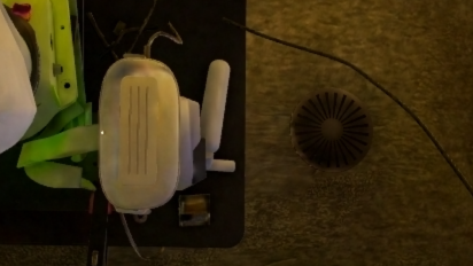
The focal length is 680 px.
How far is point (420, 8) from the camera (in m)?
1.838
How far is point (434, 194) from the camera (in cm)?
177.5
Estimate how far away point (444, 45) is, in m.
1.833
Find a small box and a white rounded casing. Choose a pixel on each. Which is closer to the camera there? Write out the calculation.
Small box: pixel (196, 210), depth ≈ 93.9 cm
White rounded casing: pixel (124, 146), depth ≈ 73.0 cm
Compare the depths: 73.0 < 93.9
Closer: white rounded casing
